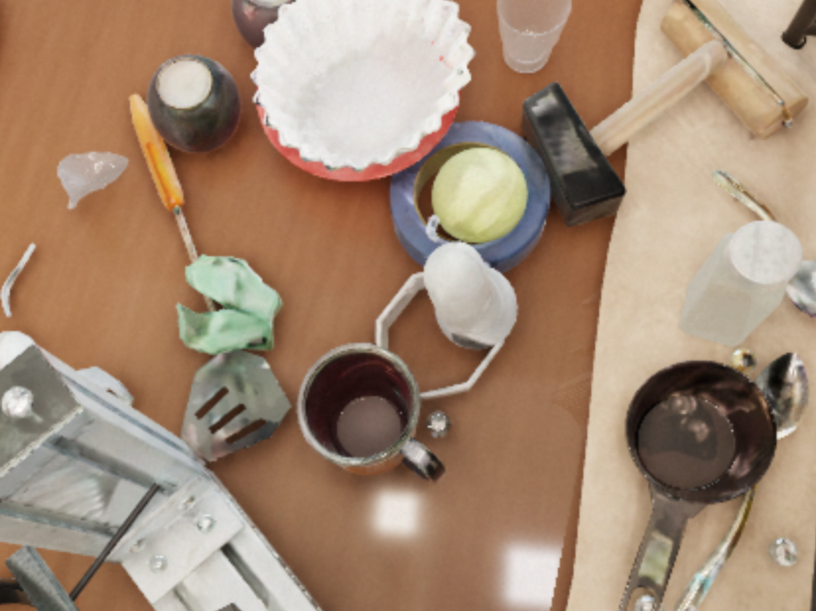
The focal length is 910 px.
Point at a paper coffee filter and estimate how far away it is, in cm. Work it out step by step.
Position in the image: (332, 62)
Edges: (279, 134), (441, 0)
Size in the image = √((441 − 279)² + (134 − 0)²) = 210 px
Real size ≈ 14.9 cm
Depth = focal length × real size ÷ size in the image = 910 × 14.9 ÷ 210 = 64.6 cm
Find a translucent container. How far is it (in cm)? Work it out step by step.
Position in the image: (740, 284)
Edges: (707, 259), (776, 308)
Size in the image = √((776 − 707)² + (308 − 259)²) = 85 px
Real size ≈ 5.2 cm
Depth = focal length × real size ÷ size in the image = 910 × 5.2 ÷ 85 = 55.7 cm
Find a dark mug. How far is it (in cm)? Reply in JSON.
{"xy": [341, 418], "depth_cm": 63.1}
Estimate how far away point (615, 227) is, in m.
0.643
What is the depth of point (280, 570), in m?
0.578
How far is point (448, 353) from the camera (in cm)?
64.1
